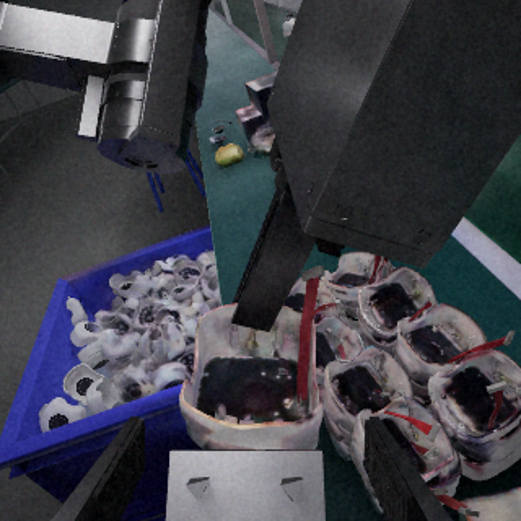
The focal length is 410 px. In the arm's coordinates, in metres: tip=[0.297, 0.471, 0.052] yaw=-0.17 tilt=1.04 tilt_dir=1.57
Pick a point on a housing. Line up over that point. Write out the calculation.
Housing: at (499, 372)
Spot straight below the gripper: (262, 456)
Error right in the picture ≈ 0.182 m
Error up in the picture ≈ 0.159 m
Picture right, in the arm's axes = (cos(yaw), sin(yaw)) = (cos(-0.17), sin(-0.17)) = (0.986, -0.169)
Picture up, in the arm's axes = (-sin(yaw), cos(yaw)) = (0.169, 0.986)
Move = error right · picture right + error up · picture up = 0.182 · (0.986, -0.169) + 0.159 · (0.169, 0.986) = (0.206, 0.126) m
Target = tip + move = (0.297, 0.471) + (0.206, 0.126) = (0.503, 0.597) m
Distance to move = √(0.206² + 0.126²) = 0.241 m
Lined up before moving (within 0.02 m)? 0.241 ≥ 0.02, so no
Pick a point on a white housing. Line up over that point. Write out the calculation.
White housing: at (417, 298)
Spot straight below the gripper: (262, 456)
Error right in the picture ≈ 0.141 m
Error up in the picture ≈ 0.282 m
Picture right, in the arm's axes = (cos(yaw), sin(yaw)) = (cos(-0.17), sin(-0.17)) = (0.986, -0.169)
Picture up, in the arm's axes = (-sin(yaw), cos(yaw)) = (0.169, 0.986)
Move = error right · picture right + error up · picture up = 0.141 · (0.986, -0.169) + 0.282 · (0.169, 0.986) = (0.187, 0.254) m
Target = tip + move = (0.297, 0.471) + (0.187, 0.254) = (0.484, 0.725) m
Distance to move = √(0.187² + 0.254²) = 0.315 m
Lined up before moving (within 0.02 m)? 0.315 ≥ 0.02, so no
